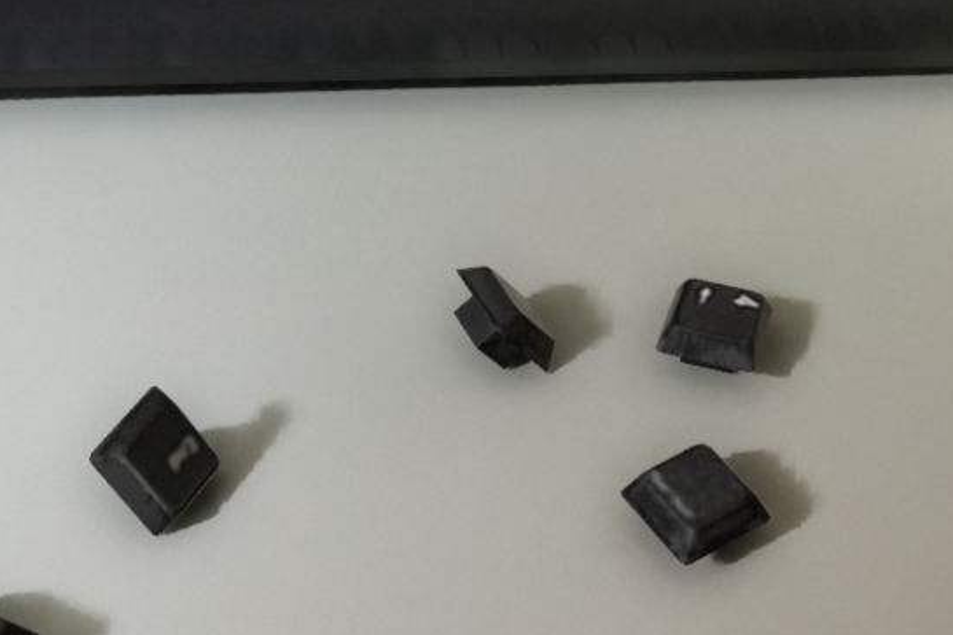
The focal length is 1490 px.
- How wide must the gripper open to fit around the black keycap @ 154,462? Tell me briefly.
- About 0.7 inches across.
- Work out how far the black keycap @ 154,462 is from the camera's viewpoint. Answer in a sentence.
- I'd estimate 9.3 inches.
